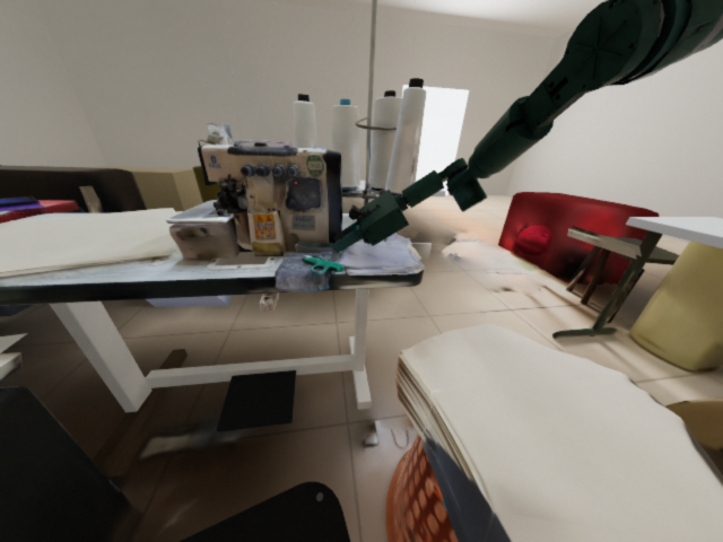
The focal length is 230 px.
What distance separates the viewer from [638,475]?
0.325 meters

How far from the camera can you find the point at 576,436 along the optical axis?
0.363 m

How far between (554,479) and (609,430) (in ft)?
0.527

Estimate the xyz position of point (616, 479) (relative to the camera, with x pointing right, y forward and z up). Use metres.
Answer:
(0.350, 0.319, -0.286)

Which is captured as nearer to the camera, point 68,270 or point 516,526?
point 516,526

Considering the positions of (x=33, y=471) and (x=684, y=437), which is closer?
(x=684, y=437)

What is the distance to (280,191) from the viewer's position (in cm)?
52.6

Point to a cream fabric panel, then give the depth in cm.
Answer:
(146, 226), 65.3 cm

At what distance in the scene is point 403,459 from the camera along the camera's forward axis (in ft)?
2.623

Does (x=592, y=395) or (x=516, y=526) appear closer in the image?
(x=516, y=526)

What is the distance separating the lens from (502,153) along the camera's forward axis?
332 millimetres

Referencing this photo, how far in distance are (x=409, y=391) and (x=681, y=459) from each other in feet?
1.338

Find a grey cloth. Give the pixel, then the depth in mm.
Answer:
(296,277), 469 mm

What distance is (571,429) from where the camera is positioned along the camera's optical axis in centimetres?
37.1

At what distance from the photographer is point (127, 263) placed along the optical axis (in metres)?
0.483

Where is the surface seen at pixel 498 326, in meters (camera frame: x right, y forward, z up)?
(0.357, 0.604, -0.146)

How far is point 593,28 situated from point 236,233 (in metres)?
0.599

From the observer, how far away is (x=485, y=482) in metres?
0.305

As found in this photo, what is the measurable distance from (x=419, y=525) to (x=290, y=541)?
294mm
